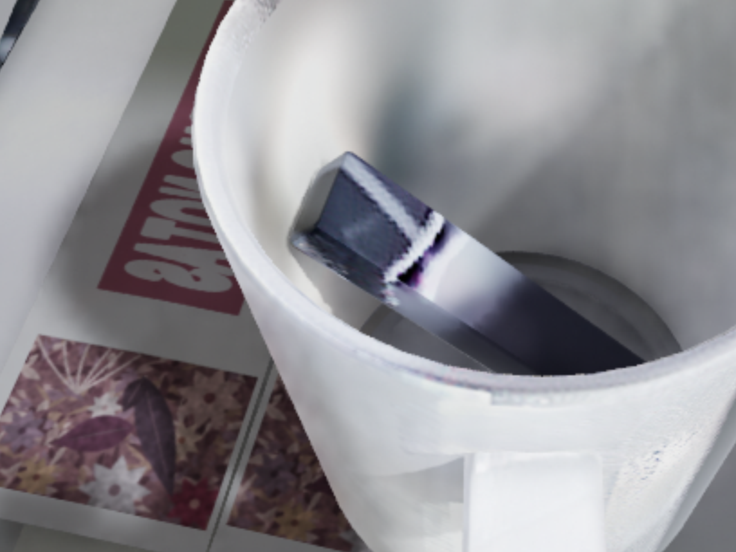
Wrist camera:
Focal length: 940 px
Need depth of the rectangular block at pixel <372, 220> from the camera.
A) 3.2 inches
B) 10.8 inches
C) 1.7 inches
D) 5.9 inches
D)
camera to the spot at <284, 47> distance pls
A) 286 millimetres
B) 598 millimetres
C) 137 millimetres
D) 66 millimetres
C)
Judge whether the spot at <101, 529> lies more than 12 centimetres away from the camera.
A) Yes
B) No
A)
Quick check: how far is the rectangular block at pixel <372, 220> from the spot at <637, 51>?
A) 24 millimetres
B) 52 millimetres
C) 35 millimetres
B)
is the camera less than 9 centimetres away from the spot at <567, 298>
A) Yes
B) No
B)
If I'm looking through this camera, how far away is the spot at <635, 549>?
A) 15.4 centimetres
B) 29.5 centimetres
A)
